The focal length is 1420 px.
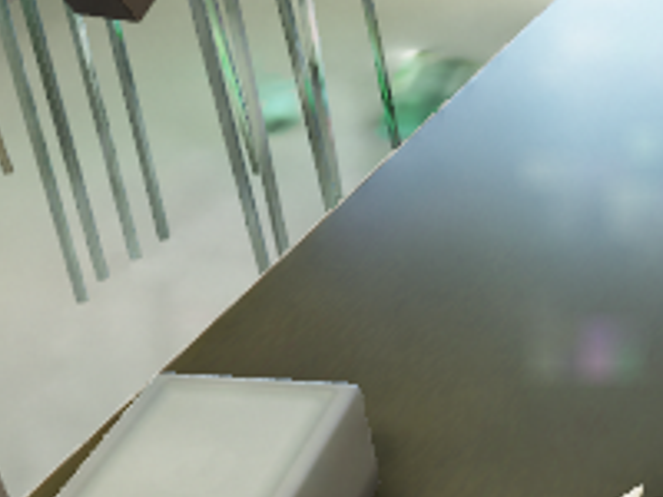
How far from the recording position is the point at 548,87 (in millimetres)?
535

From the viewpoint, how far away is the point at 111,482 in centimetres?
30.9

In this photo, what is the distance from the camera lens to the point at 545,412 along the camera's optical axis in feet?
1.158

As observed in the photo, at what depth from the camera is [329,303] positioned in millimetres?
420

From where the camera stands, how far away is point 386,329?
402 millimetres

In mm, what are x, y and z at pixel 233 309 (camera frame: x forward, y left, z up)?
(427, 28, -18)

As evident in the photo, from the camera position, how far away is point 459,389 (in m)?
0.369

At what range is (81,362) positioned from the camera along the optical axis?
1.880m

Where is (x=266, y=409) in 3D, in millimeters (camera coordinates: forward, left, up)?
(323, 14, -36)

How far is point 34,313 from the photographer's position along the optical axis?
2017mm

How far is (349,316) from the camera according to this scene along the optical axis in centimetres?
41.2

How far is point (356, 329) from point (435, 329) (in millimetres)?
23

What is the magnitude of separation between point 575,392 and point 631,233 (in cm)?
8.5

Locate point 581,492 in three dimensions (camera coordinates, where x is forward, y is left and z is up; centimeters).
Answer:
(32.3, -5.7, -5.6)
